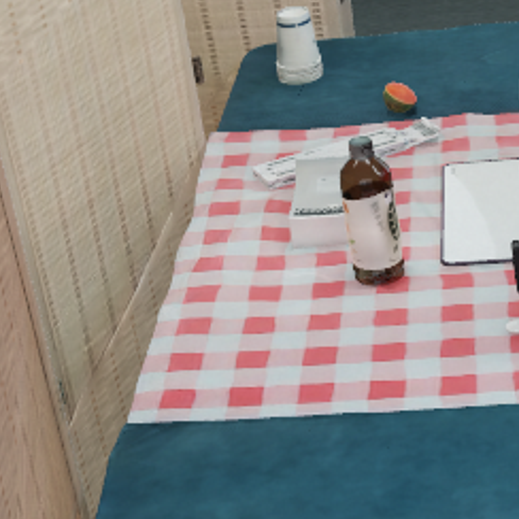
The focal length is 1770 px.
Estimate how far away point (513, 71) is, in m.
2.804
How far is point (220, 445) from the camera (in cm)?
194.4
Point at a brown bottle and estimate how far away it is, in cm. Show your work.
Position in the image: (366, 252)
Edges: (345, 225), (397, 216)
Span in pixels = sqrt((397 - 345)**2 + (225 - 216)**2) = 53 px
True span ~ 6.6 cm
Distance from the camera = focal length * true span / span in pixels = 1770 * 6.6 / 53 = 220.4 cm
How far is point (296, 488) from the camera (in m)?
1.849
